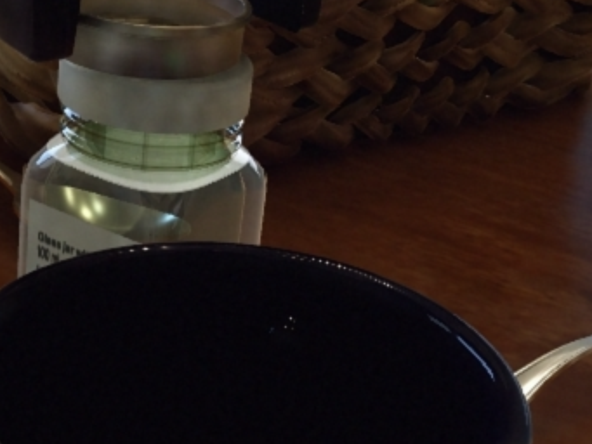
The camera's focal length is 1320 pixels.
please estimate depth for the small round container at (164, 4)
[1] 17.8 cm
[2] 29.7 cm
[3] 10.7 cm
[2] 29.7 cm

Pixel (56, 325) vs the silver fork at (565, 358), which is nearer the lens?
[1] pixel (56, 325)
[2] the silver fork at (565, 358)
[1] pixel (56, 325)

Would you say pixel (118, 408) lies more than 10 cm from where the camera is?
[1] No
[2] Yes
[2] Yes

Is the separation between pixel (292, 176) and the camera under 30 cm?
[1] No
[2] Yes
[1] No

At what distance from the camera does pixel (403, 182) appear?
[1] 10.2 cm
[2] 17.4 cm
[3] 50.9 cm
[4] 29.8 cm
[3] 50.9 cm

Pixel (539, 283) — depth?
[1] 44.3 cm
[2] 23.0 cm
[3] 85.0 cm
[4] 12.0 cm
[1] 44.3 cm

